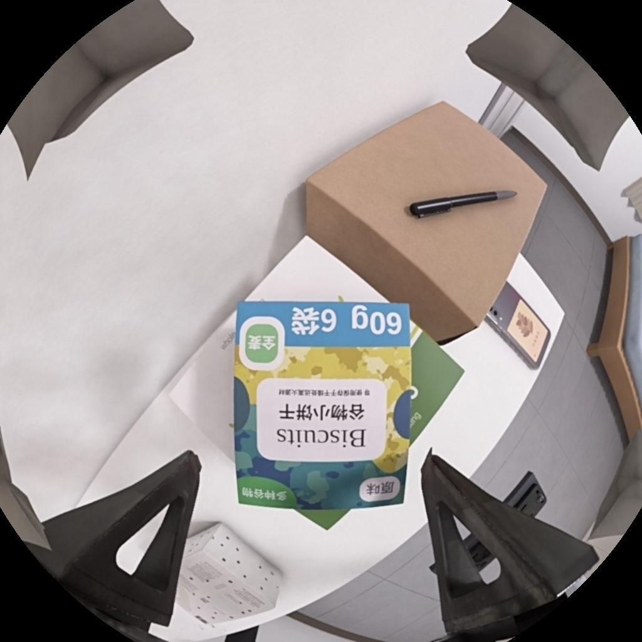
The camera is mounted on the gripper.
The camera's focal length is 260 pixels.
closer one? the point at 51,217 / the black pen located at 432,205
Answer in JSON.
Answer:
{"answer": "point at 51,217"}
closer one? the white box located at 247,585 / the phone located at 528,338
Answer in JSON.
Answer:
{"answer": "white box"}
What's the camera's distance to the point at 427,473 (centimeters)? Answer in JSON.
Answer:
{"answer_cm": 8.2}
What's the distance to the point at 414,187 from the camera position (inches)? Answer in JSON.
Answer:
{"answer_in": 7.4}
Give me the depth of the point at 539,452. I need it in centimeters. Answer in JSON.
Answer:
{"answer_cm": 91.6}
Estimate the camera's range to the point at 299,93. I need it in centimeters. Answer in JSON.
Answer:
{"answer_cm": 11.9}
